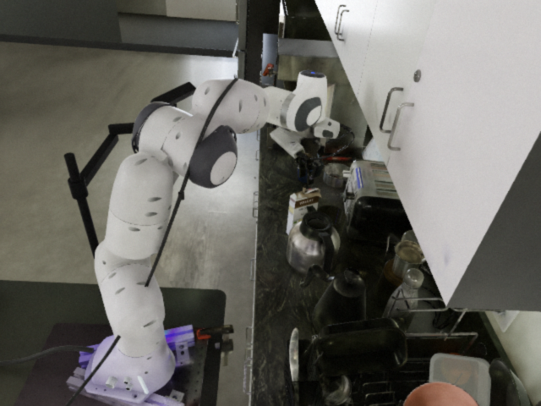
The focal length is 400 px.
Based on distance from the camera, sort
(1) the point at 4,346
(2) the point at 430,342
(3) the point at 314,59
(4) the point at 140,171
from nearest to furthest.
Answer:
(4) the point at 140,171, (2) the point at 430,342, (1) the point at 4,346, (3) the point at 314,59

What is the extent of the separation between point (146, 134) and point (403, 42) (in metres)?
0.579

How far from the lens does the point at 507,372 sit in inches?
30.98

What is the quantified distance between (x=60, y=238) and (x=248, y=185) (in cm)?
134.7

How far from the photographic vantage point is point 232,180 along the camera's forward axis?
10.336 ft

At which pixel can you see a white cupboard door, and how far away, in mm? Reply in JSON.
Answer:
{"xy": [357, 16], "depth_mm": 1292}

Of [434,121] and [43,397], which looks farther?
[43,397]

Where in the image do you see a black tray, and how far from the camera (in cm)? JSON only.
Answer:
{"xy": [348, 343], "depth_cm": 89.5}

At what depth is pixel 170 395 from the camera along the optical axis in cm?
102.8

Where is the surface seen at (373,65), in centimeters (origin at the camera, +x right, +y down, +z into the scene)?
(28.1, -37.6, 108.9)

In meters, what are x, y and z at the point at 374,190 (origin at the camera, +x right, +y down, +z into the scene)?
(0.349, -0.041, 1.328)

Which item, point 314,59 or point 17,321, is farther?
point 314,59

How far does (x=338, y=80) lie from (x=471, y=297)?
1.229 meters

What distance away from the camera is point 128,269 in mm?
802

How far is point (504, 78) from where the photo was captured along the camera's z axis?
502mm

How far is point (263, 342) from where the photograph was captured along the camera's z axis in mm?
1059

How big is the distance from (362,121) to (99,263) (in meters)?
1.300

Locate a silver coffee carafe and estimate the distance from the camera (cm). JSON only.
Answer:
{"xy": [312, 234], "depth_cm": 119.4}

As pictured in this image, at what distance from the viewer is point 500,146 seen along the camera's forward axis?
1.645ft

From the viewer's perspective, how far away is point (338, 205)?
1.562 metres
